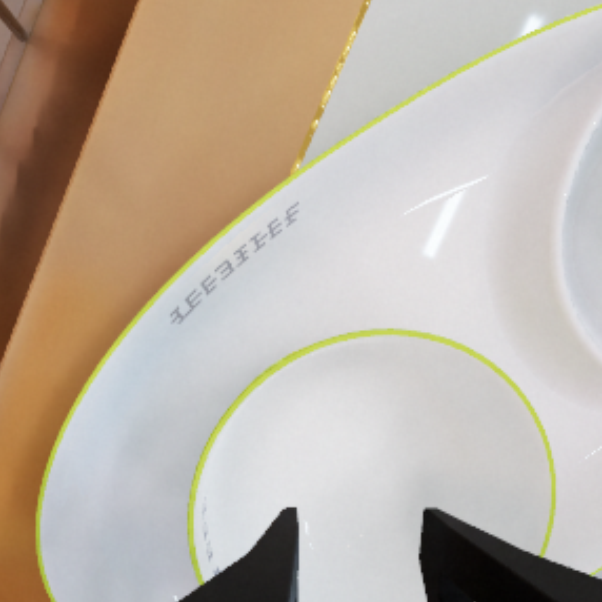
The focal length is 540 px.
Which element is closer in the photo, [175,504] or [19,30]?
[175,504]

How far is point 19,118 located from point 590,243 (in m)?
0.46

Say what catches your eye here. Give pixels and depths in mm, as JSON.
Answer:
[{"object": "wooden chair", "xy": [28, 169], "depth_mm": 486}]

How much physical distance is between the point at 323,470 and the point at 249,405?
45 mm

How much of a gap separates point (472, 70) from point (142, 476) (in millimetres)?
189

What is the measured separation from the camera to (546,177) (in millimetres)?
212

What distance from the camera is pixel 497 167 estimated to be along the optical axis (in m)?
0.23

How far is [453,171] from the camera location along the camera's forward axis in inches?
8.74

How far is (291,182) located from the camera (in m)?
0.18

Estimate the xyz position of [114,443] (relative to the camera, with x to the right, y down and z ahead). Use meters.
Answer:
(-0.071, 0.055, 0.198)

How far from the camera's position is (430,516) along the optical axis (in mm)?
107

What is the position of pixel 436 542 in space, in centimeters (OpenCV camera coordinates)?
(2.7, 4.8, 10.2)

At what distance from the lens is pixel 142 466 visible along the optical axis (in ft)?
0.68

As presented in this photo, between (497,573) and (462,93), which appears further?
(462,93)

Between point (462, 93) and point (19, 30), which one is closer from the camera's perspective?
point (462, 93)

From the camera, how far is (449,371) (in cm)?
18.2

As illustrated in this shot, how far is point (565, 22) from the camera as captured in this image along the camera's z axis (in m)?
0.20

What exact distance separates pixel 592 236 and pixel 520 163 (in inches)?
1.80
